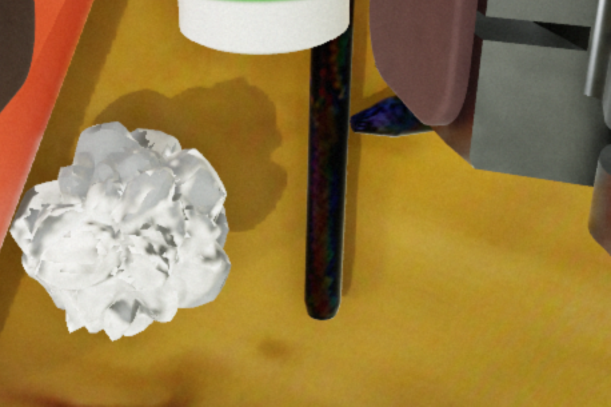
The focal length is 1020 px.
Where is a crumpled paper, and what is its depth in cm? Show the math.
Position in the image: (126, 199)
Endpoints: (28, 273), (220, 180)
Size in the image = √((220 - 28)² + (273 - 180)²) = 213 px
Actual size ≈ 5.0 cm
Depth = focal length × actual size / size in the image = 1020 × 5.0 / 213 = 23.9 cm
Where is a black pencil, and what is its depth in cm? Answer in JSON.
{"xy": [331, 110], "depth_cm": 24.7}
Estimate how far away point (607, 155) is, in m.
0.104
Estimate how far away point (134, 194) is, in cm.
22.1
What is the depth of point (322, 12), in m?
0.209
